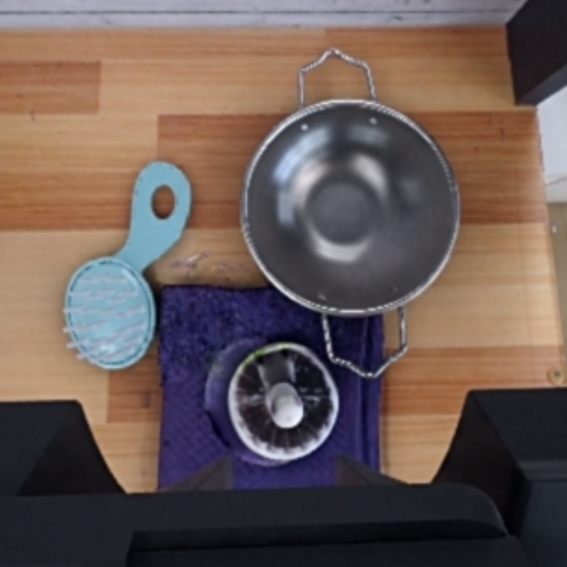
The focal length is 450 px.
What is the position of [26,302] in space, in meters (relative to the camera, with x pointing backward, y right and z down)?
(-0.228, -0.125, 0.005)

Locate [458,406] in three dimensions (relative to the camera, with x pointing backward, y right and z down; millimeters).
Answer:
(-229, 85, 55)

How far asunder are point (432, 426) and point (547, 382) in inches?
2.42

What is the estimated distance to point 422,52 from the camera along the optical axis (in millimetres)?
222

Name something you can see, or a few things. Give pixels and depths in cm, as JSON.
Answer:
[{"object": "light blue hairbrush", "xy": [108, 289], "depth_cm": 21.5}, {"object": "round knobbed disc", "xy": [290, 409], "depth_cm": 18.4}, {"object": "silver metal container", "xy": [372, 171], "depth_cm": 22.0}]

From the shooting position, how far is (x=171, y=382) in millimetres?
220

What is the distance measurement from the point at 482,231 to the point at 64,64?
23.8 cm

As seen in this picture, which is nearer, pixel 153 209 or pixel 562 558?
pixel 562 558

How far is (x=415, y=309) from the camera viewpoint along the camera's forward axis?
0.747 feet

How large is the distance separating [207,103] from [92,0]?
0.238 feet

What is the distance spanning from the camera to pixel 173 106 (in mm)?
224

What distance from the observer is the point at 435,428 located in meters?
0.230

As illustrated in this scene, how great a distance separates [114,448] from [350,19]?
0.245 m

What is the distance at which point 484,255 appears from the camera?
22.6 cm

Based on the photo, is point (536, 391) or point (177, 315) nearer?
point (536, 391)

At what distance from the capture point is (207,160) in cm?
22.5

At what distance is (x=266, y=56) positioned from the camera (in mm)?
223
